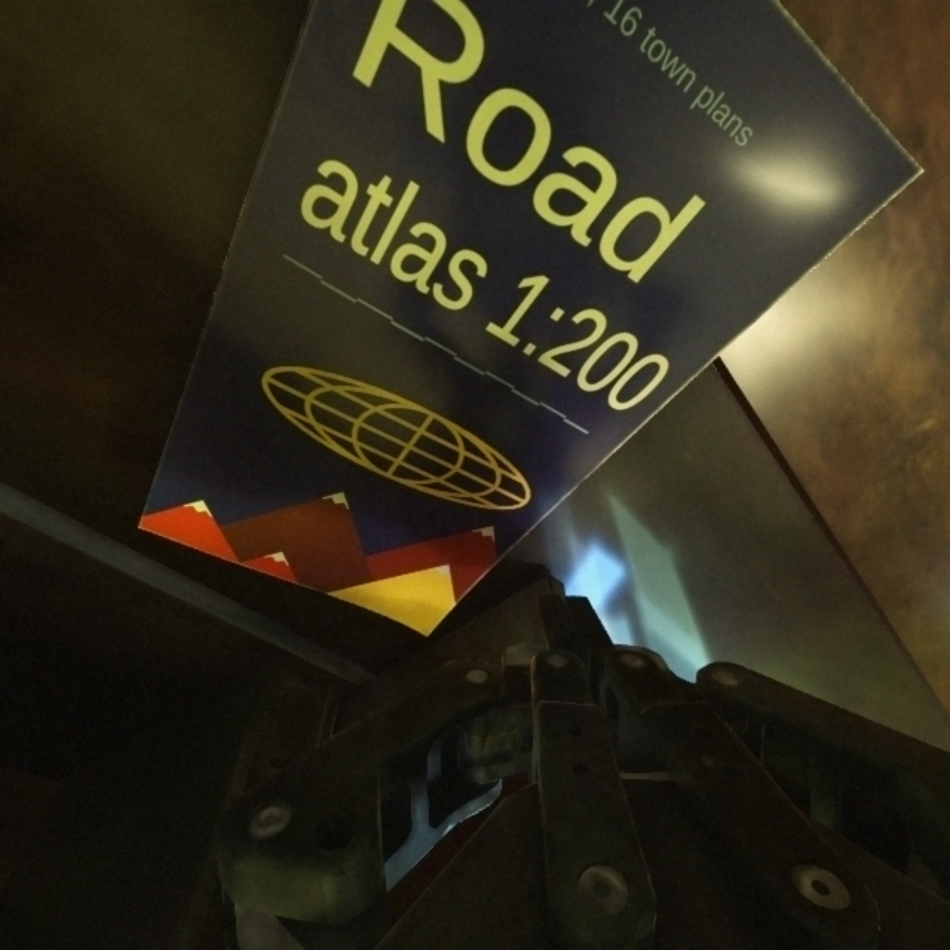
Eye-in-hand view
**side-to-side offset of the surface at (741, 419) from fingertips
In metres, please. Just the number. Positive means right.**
0.063

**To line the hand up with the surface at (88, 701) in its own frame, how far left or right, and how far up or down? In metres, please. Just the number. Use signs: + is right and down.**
[-0.238, 0.099]

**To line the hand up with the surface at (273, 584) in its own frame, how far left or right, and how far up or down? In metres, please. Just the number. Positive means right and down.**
[-0.114, 0.014]

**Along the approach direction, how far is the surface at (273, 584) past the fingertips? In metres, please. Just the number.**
0.073

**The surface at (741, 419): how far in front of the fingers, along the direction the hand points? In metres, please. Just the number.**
0.025

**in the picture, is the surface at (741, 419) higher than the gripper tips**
yes

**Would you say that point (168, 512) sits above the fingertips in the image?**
yes

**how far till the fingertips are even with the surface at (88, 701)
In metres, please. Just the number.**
0.119

